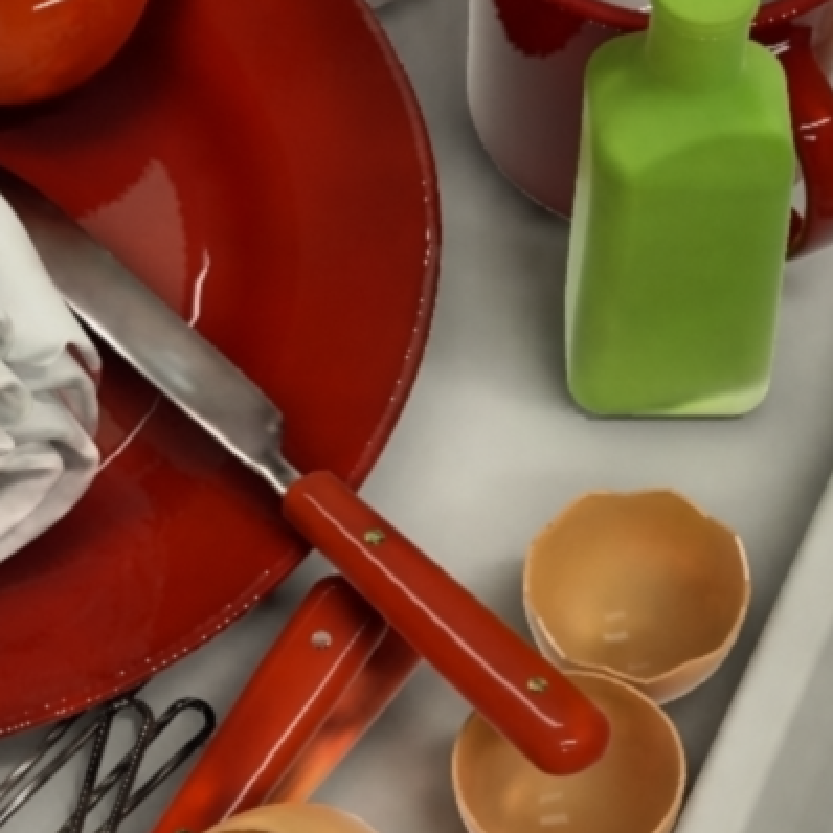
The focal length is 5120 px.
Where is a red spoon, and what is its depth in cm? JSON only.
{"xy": [298, 656], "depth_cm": 100.4}
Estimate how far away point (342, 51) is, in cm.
108.9
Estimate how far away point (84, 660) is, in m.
1.006
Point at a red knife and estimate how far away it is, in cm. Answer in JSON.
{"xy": [505, 683], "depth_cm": 97.2}
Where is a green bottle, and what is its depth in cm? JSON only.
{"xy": [660, 277], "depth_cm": 102.0}
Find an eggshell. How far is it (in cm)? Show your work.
Pixel: (608, 593)
Opposite edges: (527, 549), (742, 623)
Size in the image = √((742 - 527)² + (623 - 549)²) = 227 px
Physical size ≈ 4.5 cm
Depth = focal length × physical size / size in the image = 5120 × 4.5 / 227 = 101.5 cm
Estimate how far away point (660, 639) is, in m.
1.028
